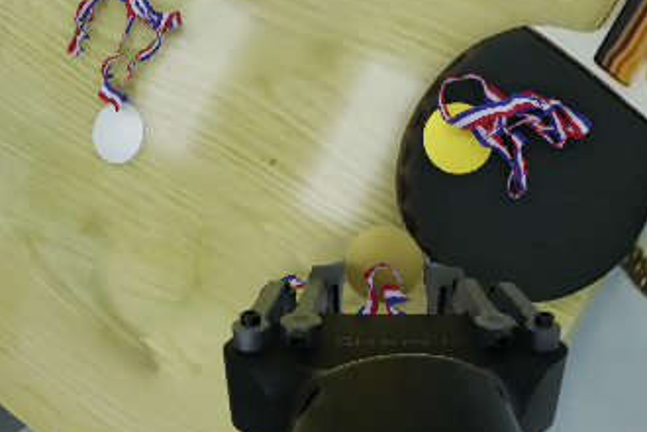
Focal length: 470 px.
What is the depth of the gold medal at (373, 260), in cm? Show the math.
Physical size ≈ 4.0 cm
Opposite edges: (345, 251), (421, 275)
Size in pixels = √((421 − 345)² + (275 − 251)²) = 80 px
Distance = focal length × physical size ÷ size in pixels = 470 × 4.0 ÷ 80 = 23.5 cm
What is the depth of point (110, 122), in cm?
26.6
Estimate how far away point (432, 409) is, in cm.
7.1
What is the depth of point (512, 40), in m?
0.252
